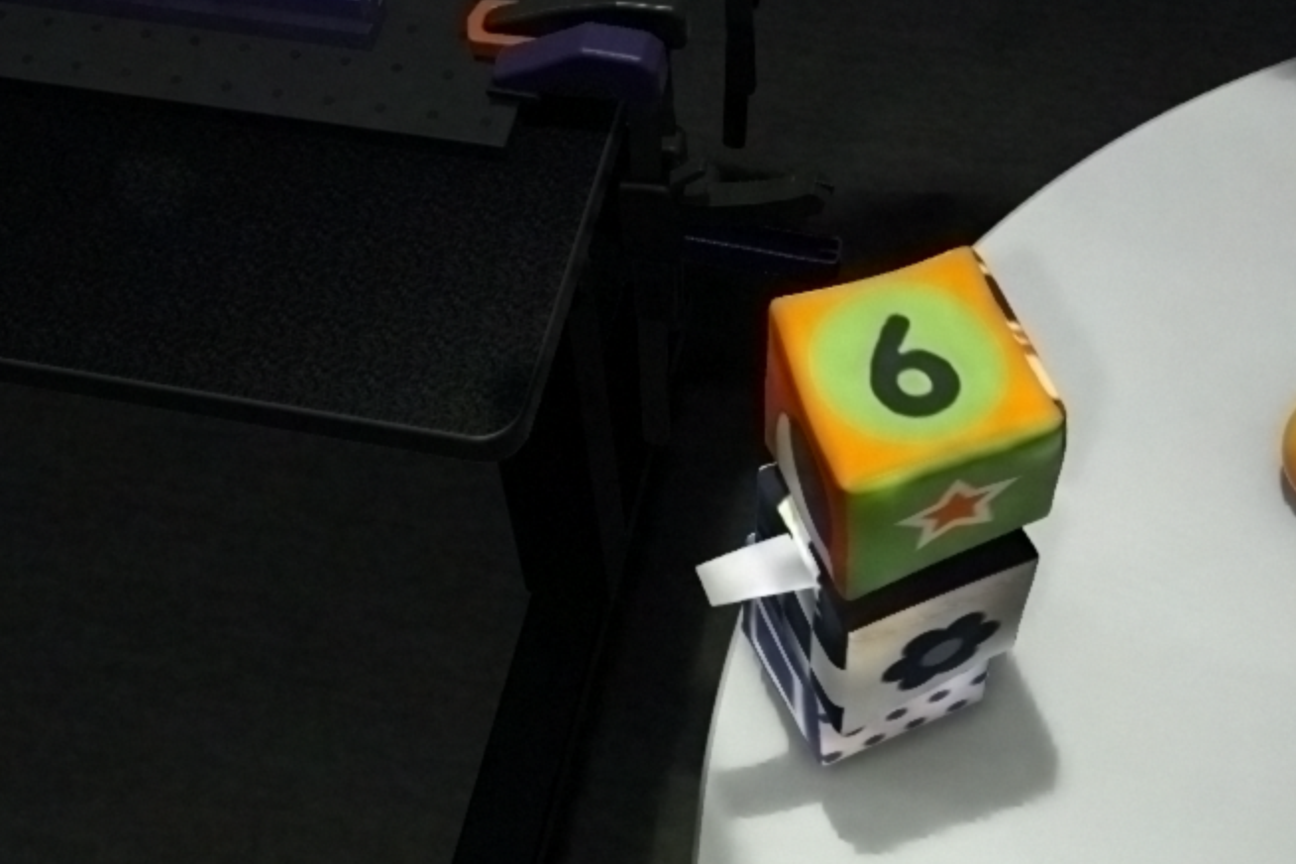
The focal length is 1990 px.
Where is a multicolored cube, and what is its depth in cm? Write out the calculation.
Position in the image: (936, 464)
Endpoints: (853, 281), (968, 548)
Span in the image = √((968 - 853)² + (548 - 281)²) = 291 px
Physical span ≈ 10.1 cm
Depth = focal length · physical span / span in the image = 1990 · 10.1 / 291 = 69.1 cm
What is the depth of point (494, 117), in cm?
91.4
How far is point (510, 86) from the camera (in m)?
0.907
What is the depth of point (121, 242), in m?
0.899
